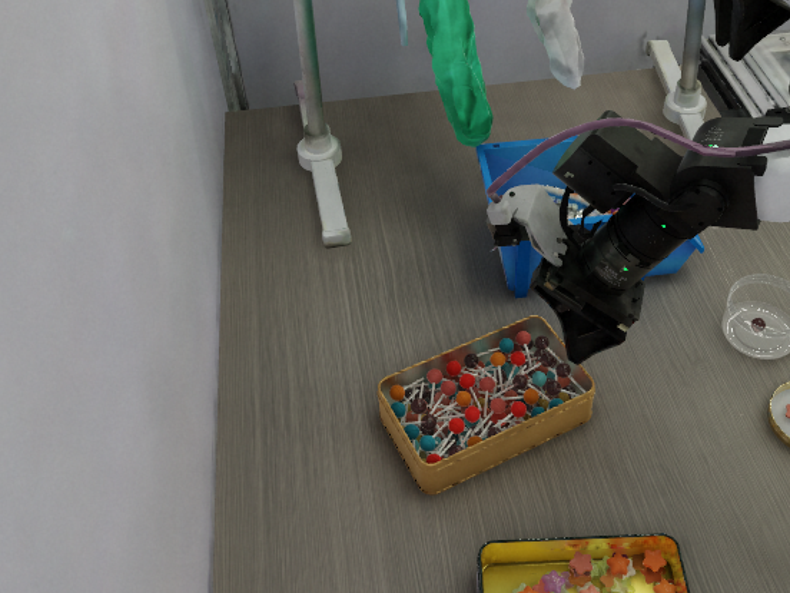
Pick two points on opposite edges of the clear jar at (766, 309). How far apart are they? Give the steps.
Real size ≈ 9.5 cm
Edges: (751, 356), (778, 276)
Size in pixels = √((778 - 751)² + (356 - 276)²) = 84 px
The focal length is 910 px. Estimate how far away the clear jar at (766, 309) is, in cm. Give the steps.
Depth = focal length × real size / size in pixels = 910 × 9.5 / 84 = 102.9 cm
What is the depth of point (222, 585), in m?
0.80
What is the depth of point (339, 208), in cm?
112.6
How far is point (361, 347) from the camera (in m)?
0.99
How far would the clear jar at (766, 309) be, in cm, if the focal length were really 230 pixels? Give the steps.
Depth = focal length × real size / size in pixels = 230 × 9.5 / 84 = 26.0 cm
